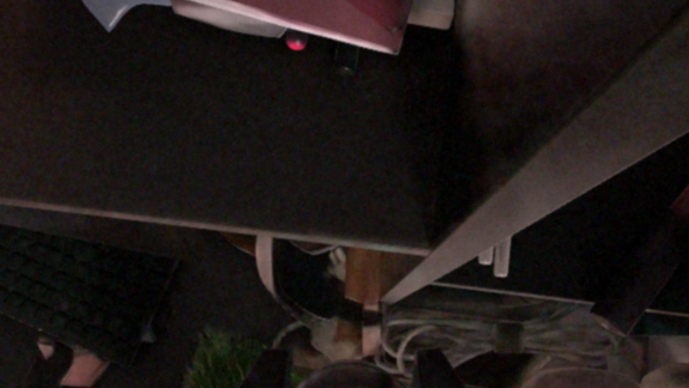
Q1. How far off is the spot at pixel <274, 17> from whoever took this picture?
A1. 23.5 cm.

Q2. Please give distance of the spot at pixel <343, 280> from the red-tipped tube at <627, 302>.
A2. 37.2 cm.

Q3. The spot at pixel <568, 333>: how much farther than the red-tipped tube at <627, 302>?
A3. 31.5 cm.

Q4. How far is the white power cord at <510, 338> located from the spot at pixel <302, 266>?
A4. 21.6 cm.

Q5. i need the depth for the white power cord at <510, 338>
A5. 66.4 cm.

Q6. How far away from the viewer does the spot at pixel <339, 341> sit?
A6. 69.7 cm.

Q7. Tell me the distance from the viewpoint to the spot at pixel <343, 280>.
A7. 71.3 cm.

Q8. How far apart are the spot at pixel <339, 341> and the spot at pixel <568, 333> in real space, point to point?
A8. 22.8 cm.

